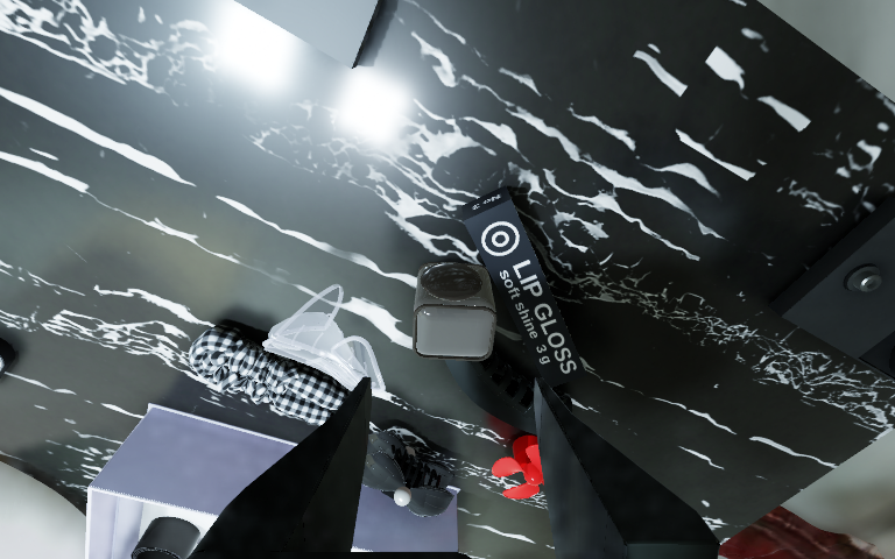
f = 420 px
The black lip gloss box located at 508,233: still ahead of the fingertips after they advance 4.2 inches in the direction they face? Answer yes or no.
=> No.
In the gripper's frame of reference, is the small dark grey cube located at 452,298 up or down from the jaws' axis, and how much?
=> Up: 1.4 inches.
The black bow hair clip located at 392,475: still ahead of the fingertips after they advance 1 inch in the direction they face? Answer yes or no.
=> Yes.
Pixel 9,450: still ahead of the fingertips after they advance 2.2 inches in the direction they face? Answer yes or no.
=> Yes.
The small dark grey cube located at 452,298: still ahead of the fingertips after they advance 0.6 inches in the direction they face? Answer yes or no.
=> Yes.
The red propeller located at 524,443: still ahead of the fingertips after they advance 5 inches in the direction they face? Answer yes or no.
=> No.
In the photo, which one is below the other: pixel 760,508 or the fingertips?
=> Pixel 760,508.
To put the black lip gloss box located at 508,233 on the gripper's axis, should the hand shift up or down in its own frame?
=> Up.
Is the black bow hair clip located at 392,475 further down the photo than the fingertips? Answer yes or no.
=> Yes.
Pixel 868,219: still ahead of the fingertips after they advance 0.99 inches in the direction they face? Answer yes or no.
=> Yes.
